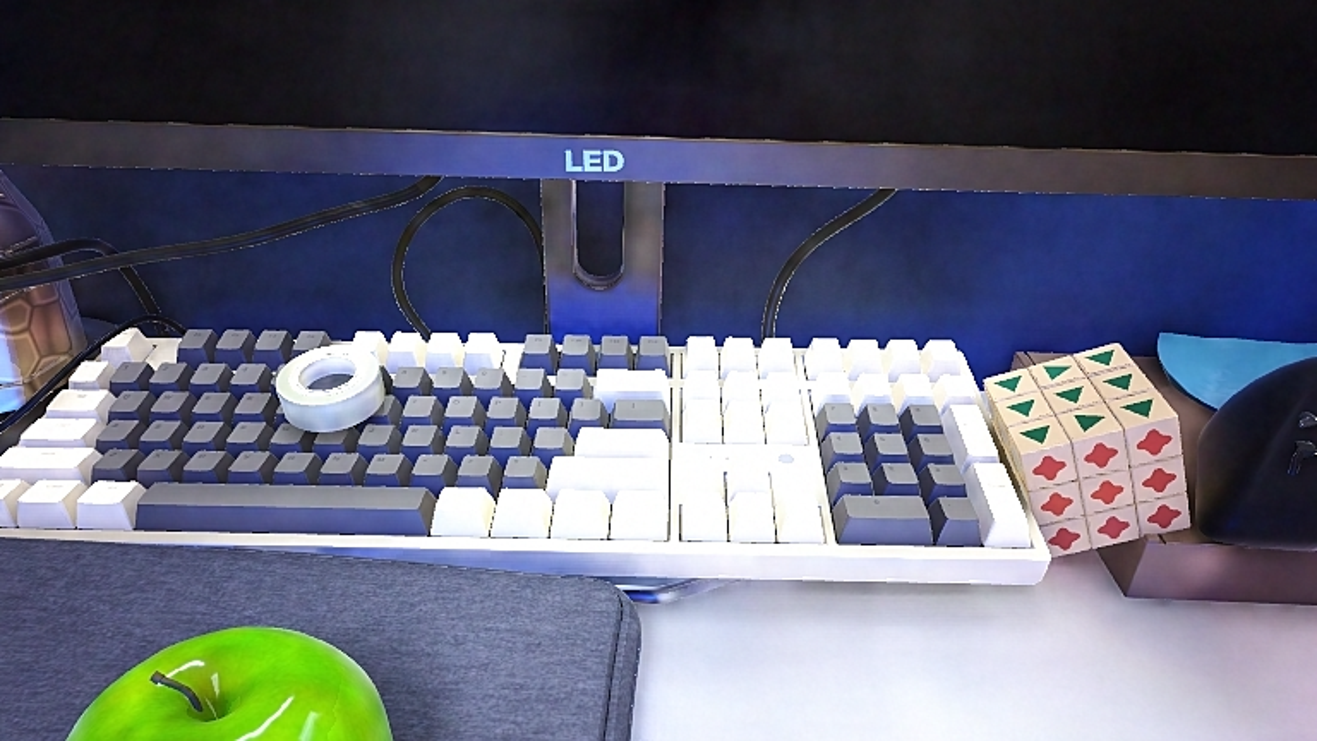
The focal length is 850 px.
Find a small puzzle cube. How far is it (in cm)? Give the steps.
Location: (1072, 463)
Edges: (1067, 357), (1118, 541)
Size in the image = sqrt((1118 - 1067)^2 + (541 - 357)^2) = 191 px
True size ≈ 7.9 cm
Depth = focal length * true size / size in the image = 850 * 7.9 / 191 = 35.2 cm
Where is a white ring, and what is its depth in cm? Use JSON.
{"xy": [335, 388], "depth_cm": 36.7}
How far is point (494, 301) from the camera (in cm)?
49.2
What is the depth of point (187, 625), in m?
0.292
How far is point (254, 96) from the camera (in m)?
0.286
